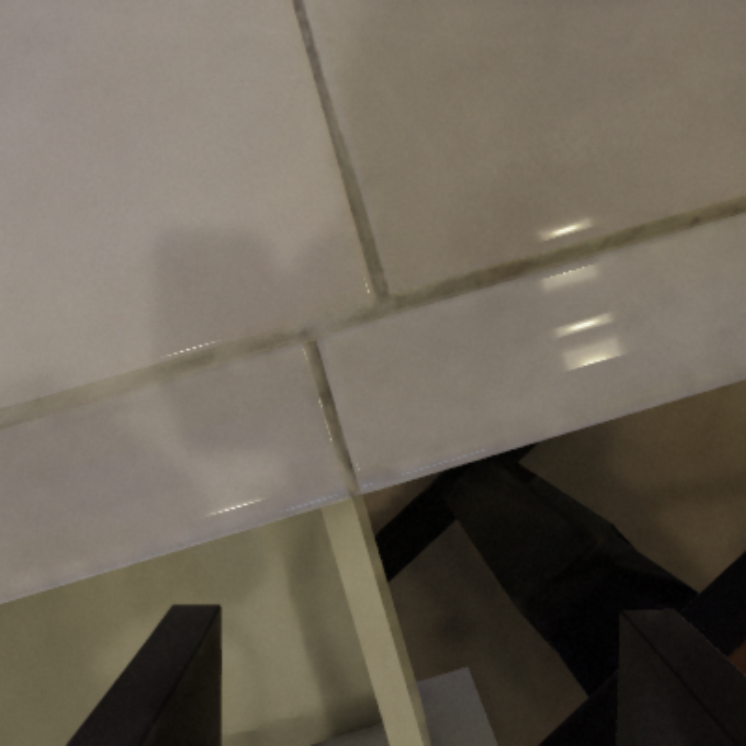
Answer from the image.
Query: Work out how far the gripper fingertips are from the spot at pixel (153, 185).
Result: Measured from the fingertips, the spot at pixel (153, 185) is 11.3 cm away.
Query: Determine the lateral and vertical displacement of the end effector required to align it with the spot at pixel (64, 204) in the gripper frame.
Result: The alignment correction needed for the spot at pixel (64, 204) in the gripper's frame is 7.4 cm left and 7.6 cm up.
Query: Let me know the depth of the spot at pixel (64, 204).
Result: Measured from the camera, the spot at pixel (64, 204) is 14.2 cm away.
